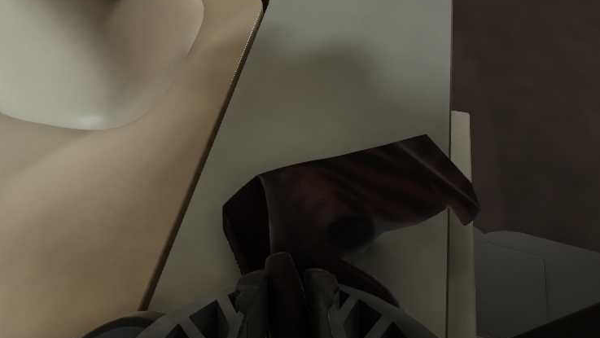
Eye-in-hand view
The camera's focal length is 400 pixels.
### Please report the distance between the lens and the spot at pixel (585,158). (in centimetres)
109

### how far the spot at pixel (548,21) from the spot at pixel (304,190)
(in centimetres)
163

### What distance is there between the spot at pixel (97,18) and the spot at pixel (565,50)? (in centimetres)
153

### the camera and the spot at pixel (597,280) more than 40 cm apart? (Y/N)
Y

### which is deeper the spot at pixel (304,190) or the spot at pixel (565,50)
spot at pixel (565,50)

